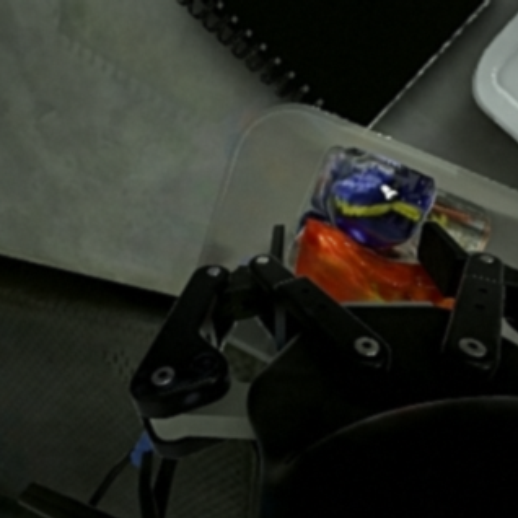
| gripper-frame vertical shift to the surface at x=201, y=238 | Down: 6.4cm |
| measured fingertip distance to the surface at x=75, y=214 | 31.4cm |
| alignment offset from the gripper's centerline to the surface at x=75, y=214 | Left: 26.7cm; down: 5.5cm |
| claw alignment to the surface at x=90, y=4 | Left: 20.5cm; up: 12.7cm |
